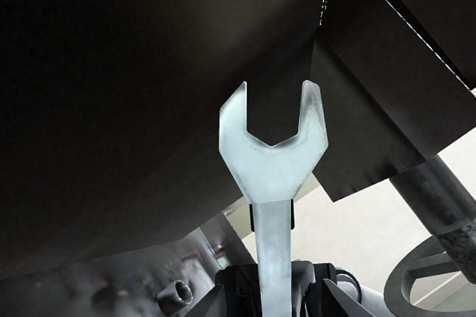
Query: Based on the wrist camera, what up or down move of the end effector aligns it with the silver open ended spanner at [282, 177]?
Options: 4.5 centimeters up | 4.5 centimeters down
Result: 4.5 centimeters up
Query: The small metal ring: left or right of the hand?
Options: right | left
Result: left
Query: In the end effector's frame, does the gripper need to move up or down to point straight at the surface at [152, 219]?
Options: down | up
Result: down
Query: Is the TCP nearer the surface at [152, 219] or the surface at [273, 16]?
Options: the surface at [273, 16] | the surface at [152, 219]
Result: the surface at [273, 16]
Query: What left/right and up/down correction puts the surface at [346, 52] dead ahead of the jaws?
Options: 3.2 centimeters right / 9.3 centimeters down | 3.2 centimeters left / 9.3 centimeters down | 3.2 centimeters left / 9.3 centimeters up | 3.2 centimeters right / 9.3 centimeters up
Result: 3.2 centimeters right / 9.3 centimeters up
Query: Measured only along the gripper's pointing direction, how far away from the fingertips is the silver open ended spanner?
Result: 1.5 centimeters
